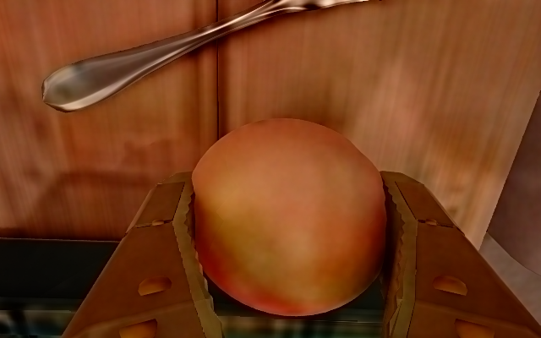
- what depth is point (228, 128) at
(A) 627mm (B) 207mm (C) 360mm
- B
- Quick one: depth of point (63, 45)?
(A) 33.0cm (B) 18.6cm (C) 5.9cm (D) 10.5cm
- B
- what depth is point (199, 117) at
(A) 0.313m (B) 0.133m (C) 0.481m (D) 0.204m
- D
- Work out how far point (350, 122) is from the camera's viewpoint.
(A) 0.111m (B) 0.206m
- B
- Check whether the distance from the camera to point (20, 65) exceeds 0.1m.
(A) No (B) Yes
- B
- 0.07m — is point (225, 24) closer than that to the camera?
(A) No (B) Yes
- A
